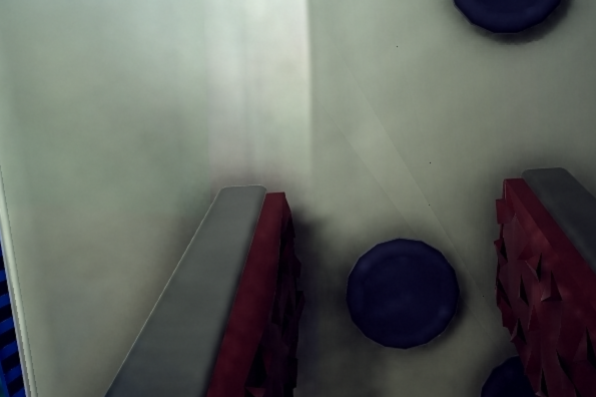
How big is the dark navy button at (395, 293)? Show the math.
Real size ≈ 1.4 cm
Opposite edges: (347, 306), (456, 279)
Apparent size = √((456 - 347)² + (306 - 279)²) = 112 px
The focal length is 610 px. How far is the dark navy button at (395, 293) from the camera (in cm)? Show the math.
Distance = focal length × real size / apparent size = 610 × 1.4 / 112 = 7.6 cm
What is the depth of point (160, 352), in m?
0.041
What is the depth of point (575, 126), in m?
0.079
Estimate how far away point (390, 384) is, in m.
0.085
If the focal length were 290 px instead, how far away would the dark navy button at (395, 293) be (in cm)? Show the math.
Distance = focal length × real size / apparent size = 290 × 1.4 / 112 = 3.6 cm
